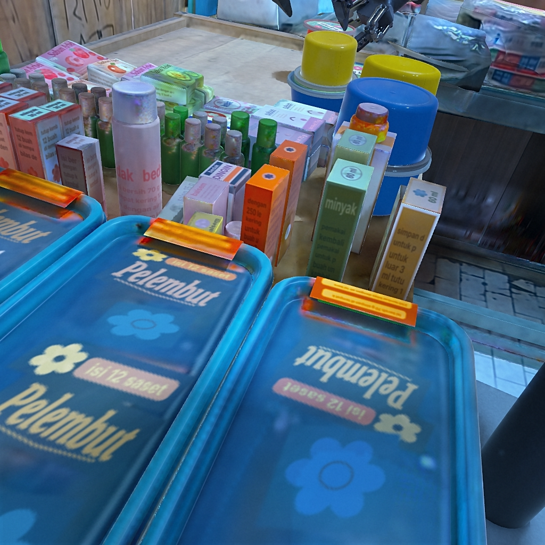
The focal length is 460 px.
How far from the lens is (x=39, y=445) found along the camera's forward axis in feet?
0.666

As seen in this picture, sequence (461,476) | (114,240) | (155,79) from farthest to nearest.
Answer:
(155,79) → (114,240) → (461,476)

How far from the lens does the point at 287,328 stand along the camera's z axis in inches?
11.02

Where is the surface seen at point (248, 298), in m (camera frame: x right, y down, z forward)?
(-0.014, 0.016, 0.280)

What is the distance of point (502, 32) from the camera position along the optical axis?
3.343ft

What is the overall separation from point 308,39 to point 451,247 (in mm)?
1567

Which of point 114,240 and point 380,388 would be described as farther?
point 114,240

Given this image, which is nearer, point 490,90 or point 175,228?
point 175,228

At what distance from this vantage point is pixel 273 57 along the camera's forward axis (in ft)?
3.370

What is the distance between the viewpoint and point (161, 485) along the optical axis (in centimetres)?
19.2

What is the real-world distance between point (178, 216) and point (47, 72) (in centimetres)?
36.9

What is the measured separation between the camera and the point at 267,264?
1.013 feet

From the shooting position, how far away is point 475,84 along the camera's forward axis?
1012 mm

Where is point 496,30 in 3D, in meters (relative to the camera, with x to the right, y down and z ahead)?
(0.494, -0.536, 1.019)

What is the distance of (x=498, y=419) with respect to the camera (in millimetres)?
1019

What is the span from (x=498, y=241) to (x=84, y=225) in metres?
2.032

